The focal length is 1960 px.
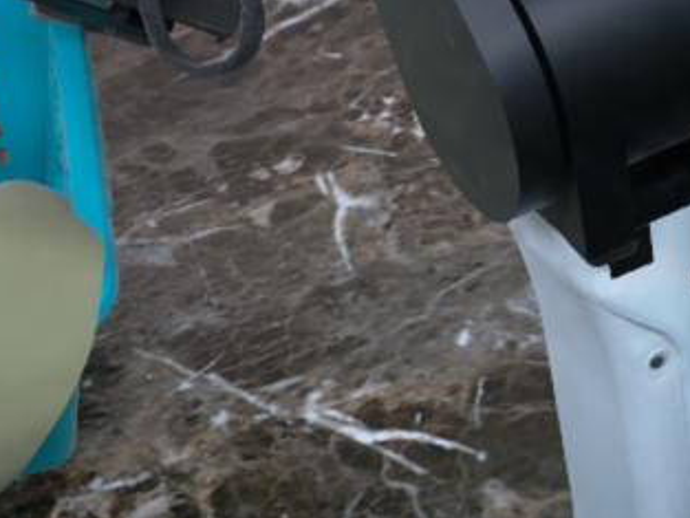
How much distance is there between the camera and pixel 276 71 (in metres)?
1.02

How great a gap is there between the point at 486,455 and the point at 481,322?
0.07m

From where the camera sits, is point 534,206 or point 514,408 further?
point 514,408

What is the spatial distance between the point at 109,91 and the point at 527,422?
0.32m

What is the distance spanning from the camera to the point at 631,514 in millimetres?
501

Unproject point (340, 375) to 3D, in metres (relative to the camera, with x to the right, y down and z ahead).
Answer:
(-0.002, 0.052, 0.871)

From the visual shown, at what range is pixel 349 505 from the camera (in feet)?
2.69

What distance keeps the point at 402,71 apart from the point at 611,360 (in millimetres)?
82

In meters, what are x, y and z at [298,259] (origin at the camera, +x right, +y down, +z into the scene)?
(-0.022, 0.000, 0.925)

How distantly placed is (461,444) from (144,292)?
0.18 metres

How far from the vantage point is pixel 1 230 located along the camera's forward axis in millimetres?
693

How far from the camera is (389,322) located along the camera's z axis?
0.89m

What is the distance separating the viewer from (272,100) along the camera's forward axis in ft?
3.31

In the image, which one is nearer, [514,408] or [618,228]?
[618,228]

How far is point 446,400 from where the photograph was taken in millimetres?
853

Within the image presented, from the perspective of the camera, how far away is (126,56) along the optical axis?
105.1 cm

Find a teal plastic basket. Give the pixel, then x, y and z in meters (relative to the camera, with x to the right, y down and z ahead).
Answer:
(65, 91), at (-0.115, -0.069, 0.801)
